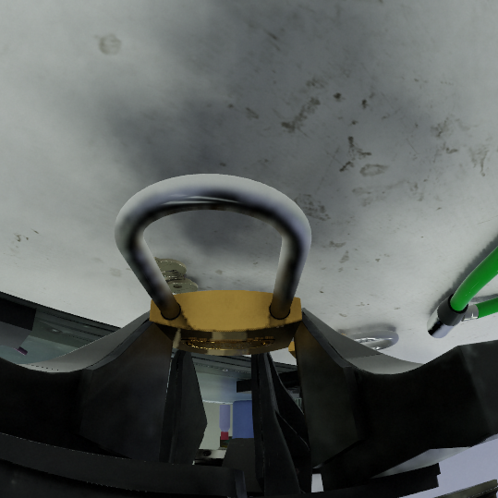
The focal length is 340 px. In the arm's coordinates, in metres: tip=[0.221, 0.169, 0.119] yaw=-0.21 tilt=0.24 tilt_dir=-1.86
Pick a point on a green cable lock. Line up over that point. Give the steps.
Green cable lock: pixel (443, 320)
Where the gripper would land: (228, 232)
Gap right in the picture: about 0.162 m
Gap up in the picture: about -0.092 m
Picture right, in the arm's axes = (cos(yaw), sin(yaw)) = (cos(-0.21), sin(-0.21)) = (0.978, -0.208)
Picture up, in the arm's axes = (-sin(yaw), cos(yaw)) = (0.208, 0.978)
Move = gap right * picture right + gap up * picture up = 0.162 * (0.978, -0.208) + (-0.092) * (0.208, 0.978) = (0.139, -0.124) m
Goal = tip + move = (0.221, 0.169) + (0.139, -0.124) = (0.360, 0.045) m
Length of the move = sqrt(0.139^2 + (-0.124)^2) = 0.186 m
Lined up already (within 0.02 m)? 0.186 >= 0.02, so no
